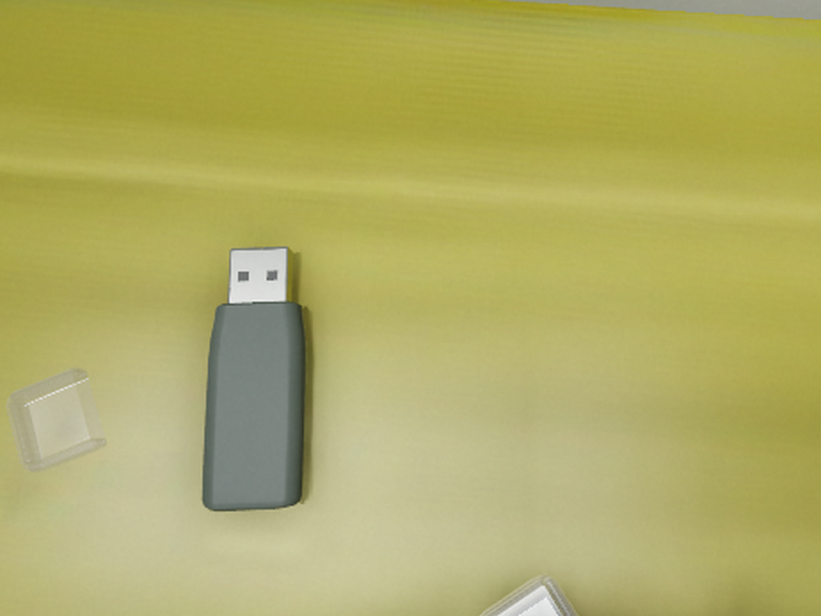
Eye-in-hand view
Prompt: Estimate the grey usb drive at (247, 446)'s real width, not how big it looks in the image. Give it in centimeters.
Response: My estimate is 1.9 cm.

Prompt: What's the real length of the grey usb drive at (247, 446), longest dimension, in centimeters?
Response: My estimate is 5.0 cm.

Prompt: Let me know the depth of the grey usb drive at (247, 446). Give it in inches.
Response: Maybe 6.5 in.

